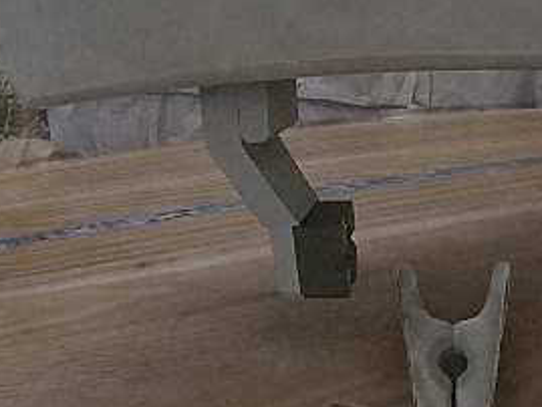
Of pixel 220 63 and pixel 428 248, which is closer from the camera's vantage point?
pixel 220 63

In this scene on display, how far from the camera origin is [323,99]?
21.85 inches

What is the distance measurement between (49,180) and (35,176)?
0.142 feet

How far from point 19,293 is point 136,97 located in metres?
0.36

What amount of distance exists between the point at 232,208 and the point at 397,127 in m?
0.28

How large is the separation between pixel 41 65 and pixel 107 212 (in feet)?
0.74

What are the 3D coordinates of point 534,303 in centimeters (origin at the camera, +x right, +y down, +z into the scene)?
(8.4, 3.3, 14.5)

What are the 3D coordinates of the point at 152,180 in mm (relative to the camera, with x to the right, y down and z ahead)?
(-92, -17, 386)

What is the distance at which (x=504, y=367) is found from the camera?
0.387 ft

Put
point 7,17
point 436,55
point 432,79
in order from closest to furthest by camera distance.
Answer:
point 436,55 < point 7,17 < point 432,79

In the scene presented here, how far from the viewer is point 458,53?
0.241 feet

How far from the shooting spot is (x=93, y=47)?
0.09 m

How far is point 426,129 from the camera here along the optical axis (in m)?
0.48

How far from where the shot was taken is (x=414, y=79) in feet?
1.84

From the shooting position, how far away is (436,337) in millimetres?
112

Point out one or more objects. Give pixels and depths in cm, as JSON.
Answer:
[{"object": "gray clothespin", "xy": [466, 377], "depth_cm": 9.8}]

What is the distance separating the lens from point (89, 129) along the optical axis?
0.53 m

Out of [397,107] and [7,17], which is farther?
[397,107]
